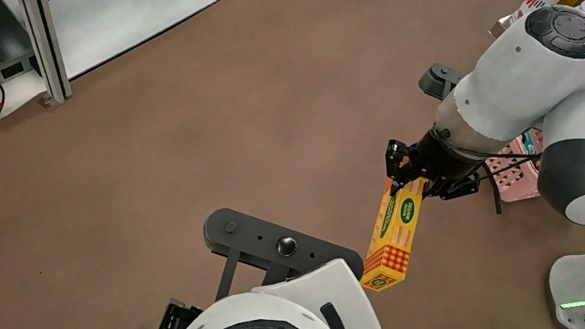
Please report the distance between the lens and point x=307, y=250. 14.8 in
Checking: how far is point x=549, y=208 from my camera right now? 46.2 in
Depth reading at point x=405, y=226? 28.7 in
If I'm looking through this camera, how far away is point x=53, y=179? 37.7 in
